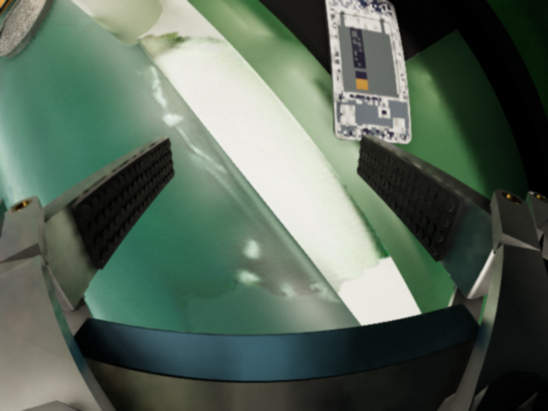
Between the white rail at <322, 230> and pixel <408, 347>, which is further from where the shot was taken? white rail at <322, 230>
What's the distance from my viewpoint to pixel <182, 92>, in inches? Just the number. 6.9
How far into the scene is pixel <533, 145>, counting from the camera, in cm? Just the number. 20.8
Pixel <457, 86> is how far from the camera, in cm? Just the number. 22.8
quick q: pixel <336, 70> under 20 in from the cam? Yes
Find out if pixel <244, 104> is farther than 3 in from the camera Yes
